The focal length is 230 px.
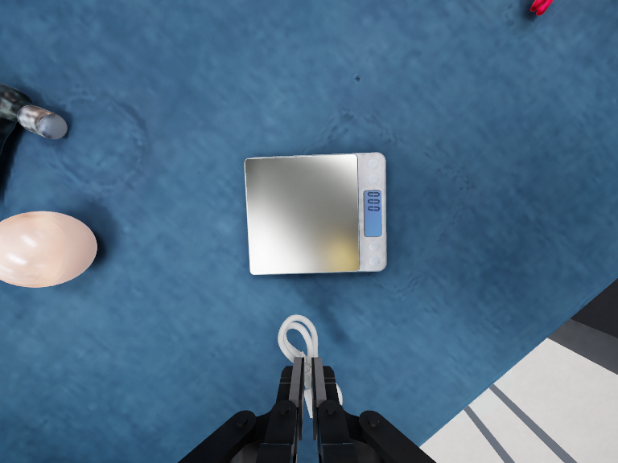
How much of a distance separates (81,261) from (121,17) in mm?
217

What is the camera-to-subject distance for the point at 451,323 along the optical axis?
0.707ft

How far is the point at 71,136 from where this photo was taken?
210mm

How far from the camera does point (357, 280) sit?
214 millimetres

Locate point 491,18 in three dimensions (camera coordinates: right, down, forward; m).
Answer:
(0.157, -0.184, 0.195)

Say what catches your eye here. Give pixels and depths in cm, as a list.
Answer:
- kitchen scale (328, 231): 19.3 cm

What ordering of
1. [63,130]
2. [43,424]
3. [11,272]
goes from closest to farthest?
[11,272] → [63,130] → [43,424]

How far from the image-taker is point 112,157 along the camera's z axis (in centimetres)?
21.0

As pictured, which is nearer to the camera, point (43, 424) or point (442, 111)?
point (442, 111)

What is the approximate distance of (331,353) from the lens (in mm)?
220

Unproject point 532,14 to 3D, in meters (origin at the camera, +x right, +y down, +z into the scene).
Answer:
(0.191, -0.186, 0.194)

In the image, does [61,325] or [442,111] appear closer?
[442,111]

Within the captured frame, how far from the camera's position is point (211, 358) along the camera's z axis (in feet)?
0.731

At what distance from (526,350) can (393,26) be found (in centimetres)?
32.1

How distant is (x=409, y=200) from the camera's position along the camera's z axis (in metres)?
0.208

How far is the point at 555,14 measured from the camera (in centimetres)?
19.4

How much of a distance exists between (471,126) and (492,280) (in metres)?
0.142

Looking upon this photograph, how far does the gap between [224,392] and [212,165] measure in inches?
8.72
